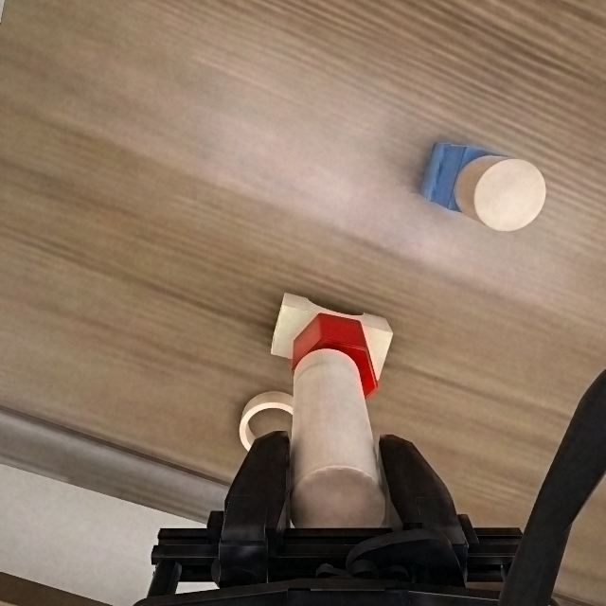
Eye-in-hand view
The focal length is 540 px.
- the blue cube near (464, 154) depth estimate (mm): 239
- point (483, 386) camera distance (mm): 331
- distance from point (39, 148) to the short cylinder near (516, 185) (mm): 240
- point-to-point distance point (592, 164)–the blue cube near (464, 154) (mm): 101
